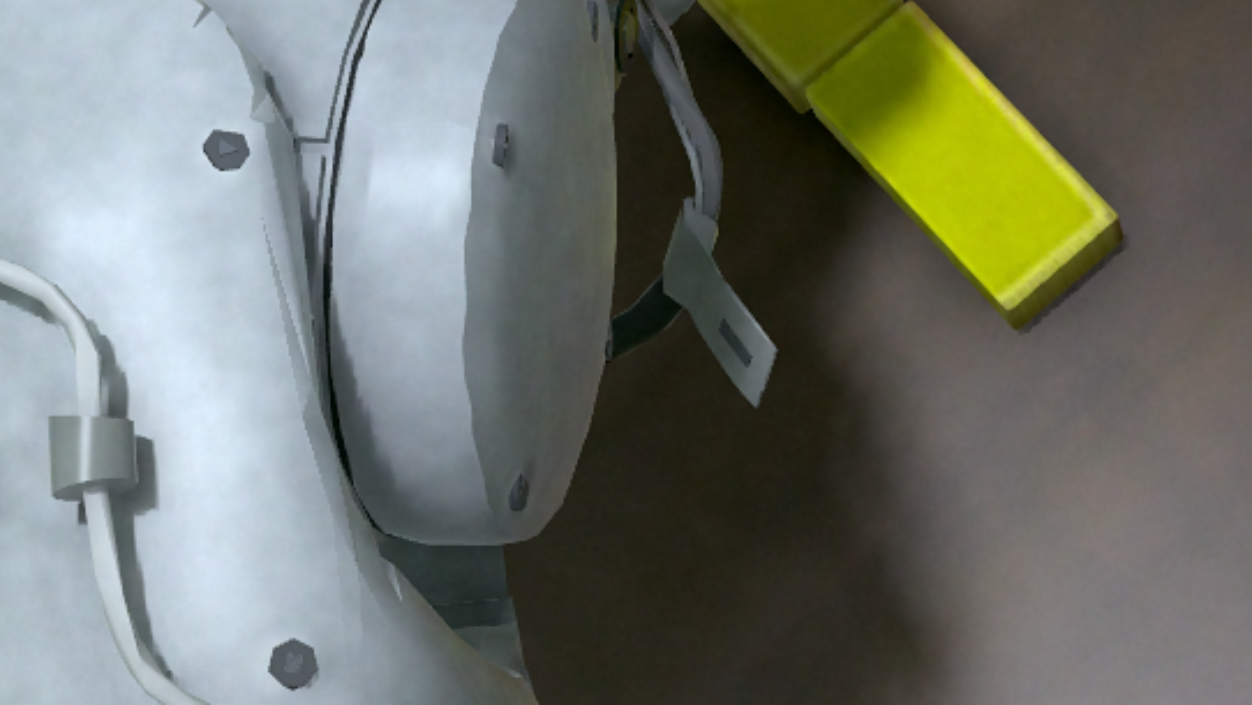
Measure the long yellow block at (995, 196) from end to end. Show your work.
Physical size: about 6.3 cm
Edges: (856, 46), (1074, 281)
Size in the image = sqrt((1074 - 856)^2 + (281 - 46)^2) = 321 px
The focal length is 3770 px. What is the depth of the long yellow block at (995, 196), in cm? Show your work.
Depth = focal length * physical size / size in the image = 3770 * 6.3 / 321 = 74.0 cm
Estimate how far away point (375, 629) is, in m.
0.423
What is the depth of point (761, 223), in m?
0.747
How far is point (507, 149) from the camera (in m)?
0.453
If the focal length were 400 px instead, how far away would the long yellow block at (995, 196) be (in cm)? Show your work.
Depth = focal length * physical size / size in the image = 400 * 6.3 / 321 = 7.9 cm
